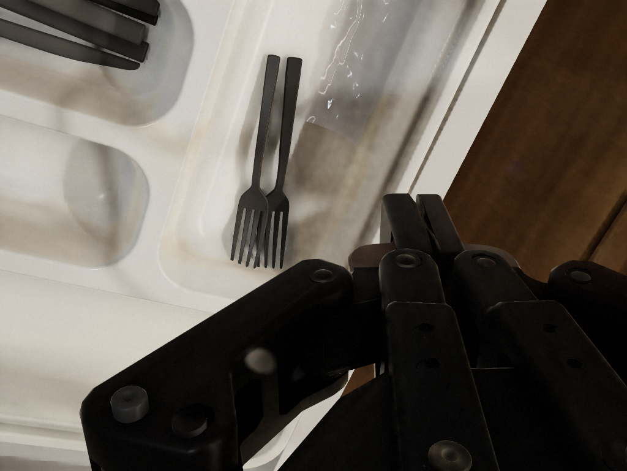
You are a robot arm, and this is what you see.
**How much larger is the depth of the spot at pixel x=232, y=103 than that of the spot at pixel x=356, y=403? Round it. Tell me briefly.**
About 18 cm.

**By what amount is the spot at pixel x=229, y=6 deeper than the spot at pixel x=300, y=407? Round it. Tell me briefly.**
Around 9 cm, I think.

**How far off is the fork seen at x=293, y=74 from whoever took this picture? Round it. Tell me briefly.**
26 cm or so.

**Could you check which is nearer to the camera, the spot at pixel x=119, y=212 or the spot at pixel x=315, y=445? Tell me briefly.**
The spot at pixel x=315, y=445, I think.

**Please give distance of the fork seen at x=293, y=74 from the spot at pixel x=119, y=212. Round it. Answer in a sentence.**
That's roughly 10 cm.

